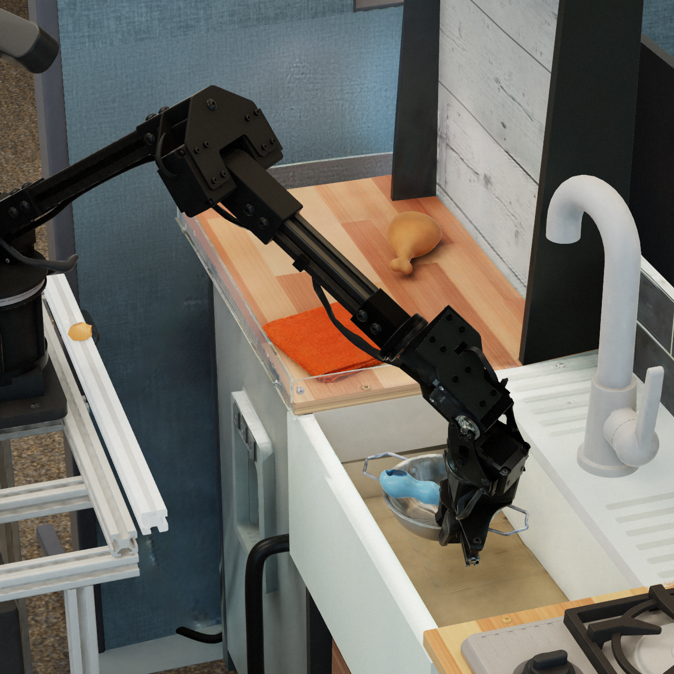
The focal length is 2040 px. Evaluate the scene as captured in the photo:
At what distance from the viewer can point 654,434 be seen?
152.1 centimetres

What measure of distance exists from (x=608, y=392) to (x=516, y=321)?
0.26 meters

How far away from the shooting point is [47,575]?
4.918 ft

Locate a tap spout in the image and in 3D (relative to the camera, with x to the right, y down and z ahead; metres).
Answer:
[621,288], at (0.209, -0.036, 1.498)

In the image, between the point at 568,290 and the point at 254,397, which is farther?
the point at 254,397

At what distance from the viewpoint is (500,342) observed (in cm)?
175.1

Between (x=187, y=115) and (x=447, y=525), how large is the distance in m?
0.37

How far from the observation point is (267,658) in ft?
6.54

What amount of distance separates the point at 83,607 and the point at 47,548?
2.814 feet

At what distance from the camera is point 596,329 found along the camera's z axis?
172.9 cm

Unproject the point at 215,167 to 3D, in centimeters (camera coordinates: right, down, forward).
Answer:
(-8.6, -11.9, 143.1)

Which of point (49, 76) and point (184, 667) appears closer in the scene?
point (49, 76)

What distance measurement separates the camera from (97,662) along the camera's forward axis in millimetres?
1550

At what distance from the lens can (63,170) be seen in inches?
60.32

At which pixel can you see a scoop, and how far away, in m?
(393, 486), 1.597 m

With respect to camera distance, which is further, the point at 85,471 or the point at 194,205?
the point at 85,471

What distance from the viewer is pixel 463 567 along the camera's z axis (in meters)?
1.64

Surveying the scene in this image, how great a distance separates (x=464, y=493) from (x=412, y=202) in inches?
21.58

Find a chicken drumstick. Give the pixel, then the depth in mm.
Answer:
(409, 241), 1869 mm

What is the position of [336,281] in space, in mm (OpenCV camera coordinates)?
(0, -39, 1446)

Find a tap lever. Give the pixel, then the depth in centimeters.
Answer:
[628,440], 151.5 centimeters
